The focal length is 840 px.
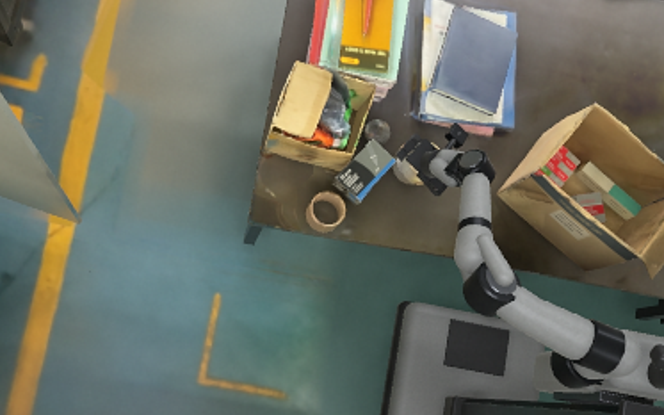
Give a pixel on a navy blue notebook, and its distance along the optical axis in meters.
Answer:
[456,72], 2.145 meters

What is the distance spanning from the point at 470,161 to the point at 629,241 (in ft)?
1.970

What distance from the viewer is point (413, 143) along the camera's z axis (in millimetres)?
1865

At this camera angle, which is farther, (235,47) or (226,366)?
(235,47)

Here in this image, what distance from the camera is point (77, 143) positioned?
276.4 cm

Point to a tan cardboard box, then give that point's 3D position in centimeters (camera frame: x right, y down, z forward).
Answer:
(299, 88), at (-7.5, -27.4, 194.9)

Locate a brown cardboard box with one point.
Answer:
(629, 161)

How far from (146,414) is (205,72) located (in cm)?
116.9

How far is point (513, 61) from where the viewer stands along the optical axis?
2235mm

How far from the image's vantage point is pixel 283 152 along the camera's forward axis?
6.677ft

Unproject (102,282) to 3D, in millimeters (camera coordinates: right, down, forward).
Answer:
(-750, 243, 2686)

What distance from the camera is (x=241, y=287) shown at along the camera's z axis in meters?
2.765

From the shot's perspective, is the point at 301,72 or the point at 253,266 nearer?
the point at 301,72

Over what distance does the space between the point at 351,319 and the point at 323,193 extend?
0.904 m

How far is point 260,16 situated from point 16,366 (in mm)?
1441

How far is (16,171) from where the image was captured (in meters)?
2.088

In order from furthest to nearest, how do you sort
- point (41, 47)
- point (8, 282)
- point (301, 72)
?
point (41, 47) → point (8, 282) → point (301, 72)

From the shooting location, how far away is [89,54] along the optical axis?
283.4 cm

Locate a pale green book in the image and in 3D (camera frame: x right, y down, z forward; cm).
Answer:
[403,9], at (16.8, -47.0, 204.2)

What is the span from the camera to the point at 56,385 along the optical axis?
2594 millimetres

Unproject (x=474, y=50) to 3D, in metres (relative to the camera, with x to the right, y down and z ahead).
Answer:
(0.360, -0.396, 2.175)
